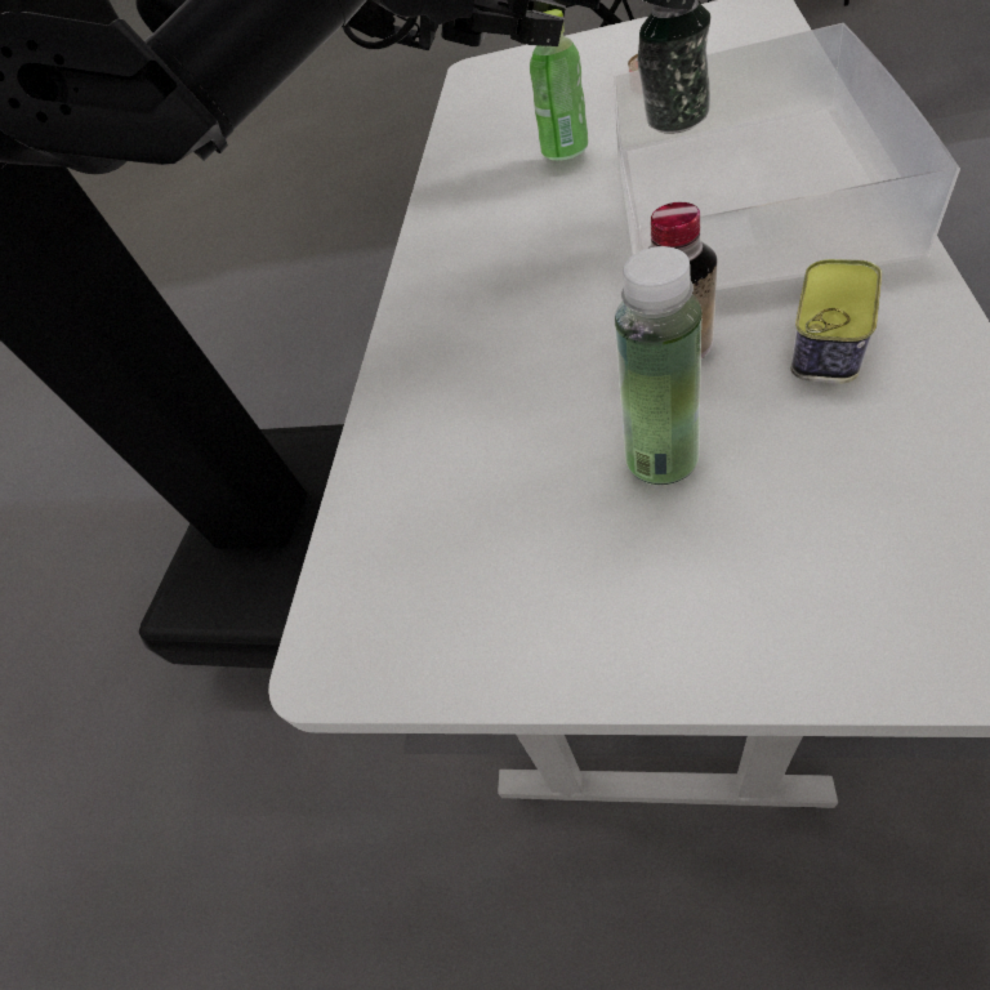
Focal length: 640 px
What gripper opening do I need for the green bottle seen at [556, 90], in cm? Round it. around 6 centimeters
Now determine: the dark bottle seen at [686, 98] or the green bottle seen at [556, 90], which is farther from the camera? the green bottle
